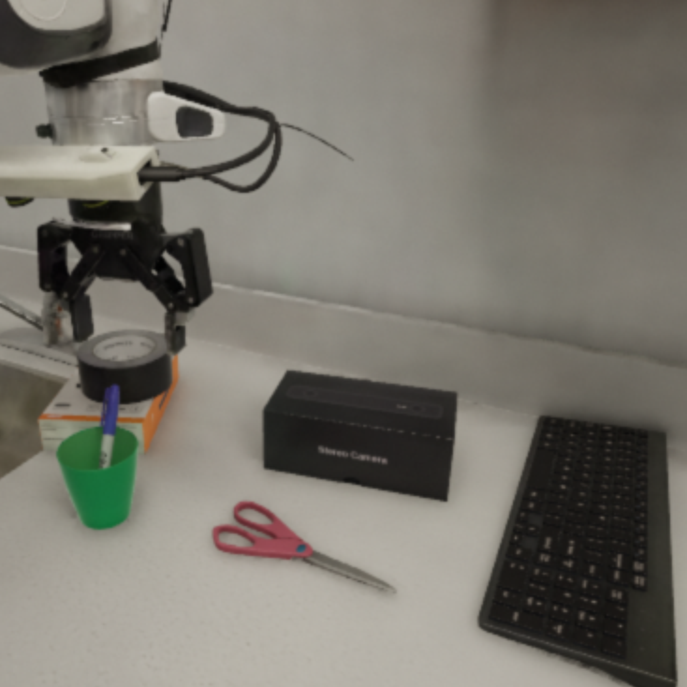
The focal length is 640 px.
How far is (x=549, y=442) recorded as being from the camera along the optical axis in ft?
2.592

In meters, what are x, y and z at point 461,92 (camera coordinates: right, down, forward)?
(0.134, -0.296, 0.765)

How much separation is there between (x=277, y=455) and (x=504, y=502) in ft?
0.787

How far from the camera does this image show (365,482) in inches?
27.71

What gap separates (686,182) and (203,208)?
2.026 ft

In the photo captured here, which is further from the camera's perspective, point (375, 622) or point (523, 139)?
point (523, 139)

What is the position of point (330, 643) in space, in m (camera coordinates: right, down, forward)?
(-0.014, 0.235, 0.522)

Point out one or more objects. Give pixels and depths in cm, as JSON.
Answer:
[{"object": "green cup", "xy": [94, 504], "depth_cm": 59.0}, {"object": "scissors", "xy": [281, 543], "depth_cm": 60.6}, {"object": "black keyboard", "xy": [573, 493], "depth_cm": 69.8}, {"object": "faucet", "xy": [66, 334], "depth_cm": 94.9}]

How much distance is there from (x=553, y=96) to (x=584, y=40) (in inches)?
2.40

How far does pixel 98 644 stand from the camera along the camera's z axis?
0.497 metres

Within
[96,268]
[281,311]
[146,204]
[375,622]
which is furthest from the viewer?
[281,311]

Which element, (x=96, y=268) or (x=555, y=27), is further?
(x=555, y=27)

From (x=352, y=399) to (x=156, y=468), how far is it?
0.770 ft

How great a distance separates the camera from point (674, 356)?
0.795 m

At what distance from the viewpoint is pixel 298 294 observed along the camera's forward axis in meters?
0.949

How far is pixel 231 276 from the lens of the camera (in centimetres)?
98.1

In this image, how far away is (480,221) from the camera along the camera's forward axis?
815 mm

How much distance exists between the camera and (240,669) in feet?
1.614
